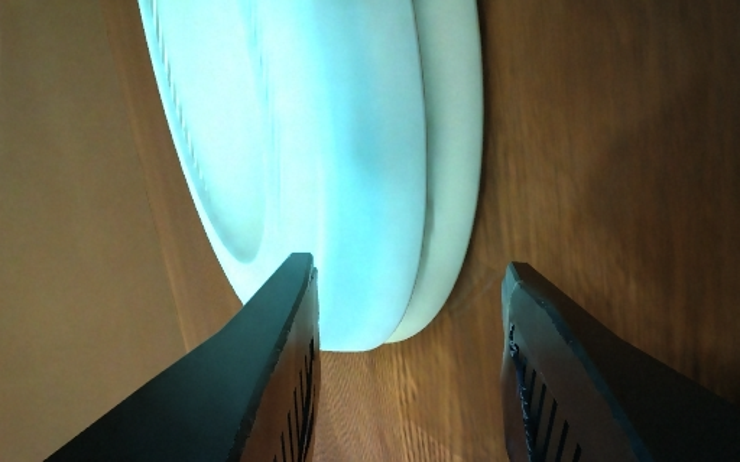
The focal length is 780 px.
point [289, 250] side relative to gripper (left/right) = left
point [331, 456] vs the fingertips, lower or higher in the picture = lower
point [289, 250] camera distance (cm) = 17.7
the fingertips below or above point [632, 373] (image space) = above
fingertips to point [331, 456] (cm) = 19.4
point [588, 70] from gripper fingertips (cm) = 4.5
